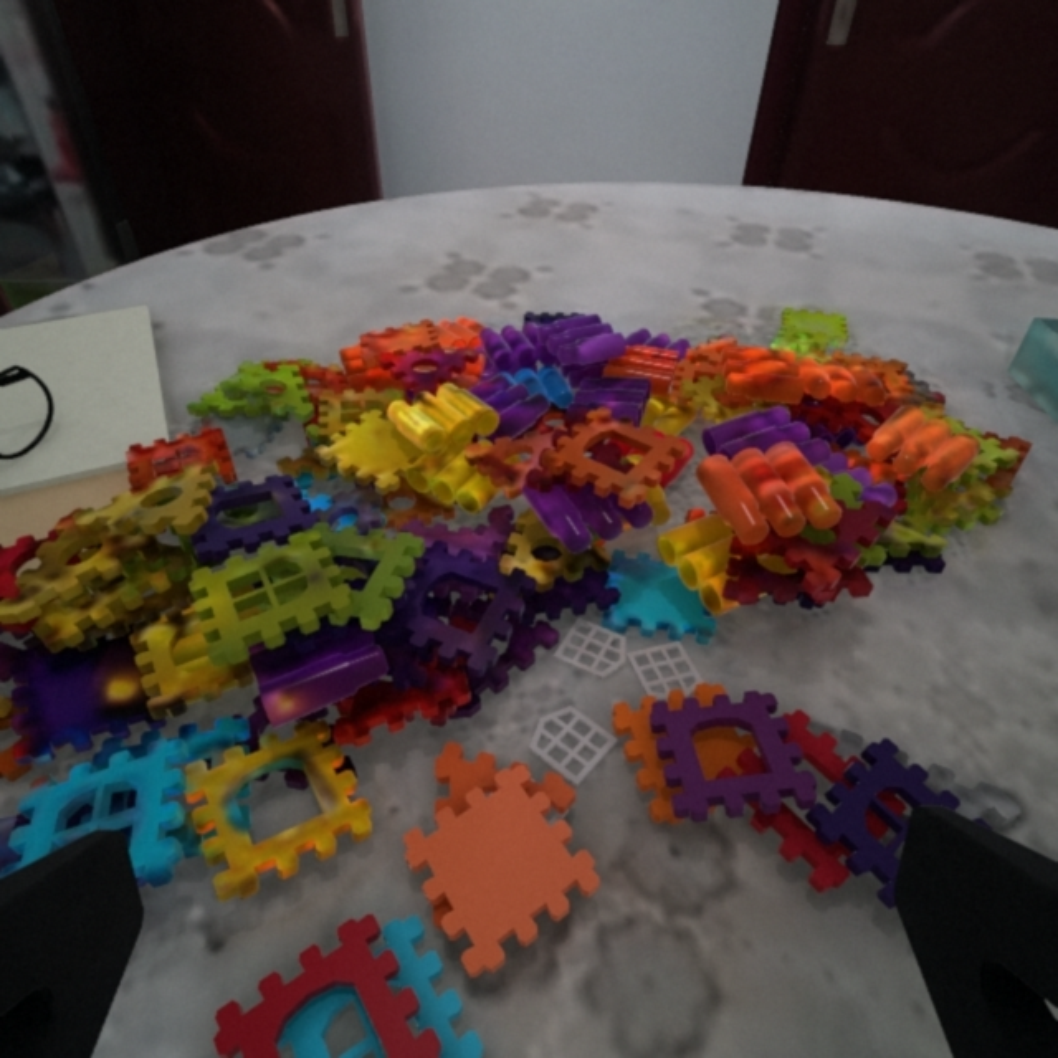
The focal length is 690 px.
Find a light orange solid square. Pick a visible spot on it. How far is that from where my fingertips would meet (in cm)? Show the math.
Where the fingertips would meet: pixel (516, 859), depth: about 8.0 cm
Light orange solid square: pixel (506, 885), depth: about 20.3 cm
Ahead = object depth - fingertip depth = 20.3 - 8.0 = 12.3 cm
Right of the fingertips: about -0.5 cm
Down from the fingertips: about 6.7 cm
Total distance = sqrt(ahead^2 + right^2 + down^2) = sqrt(12.3^2 + (-0.5)^2 + 6.7^2) = 14.0 cm
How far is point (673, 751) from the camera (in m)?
0.233
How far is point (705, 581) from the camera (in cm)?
27.5
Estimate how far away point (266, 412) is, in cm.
41.5
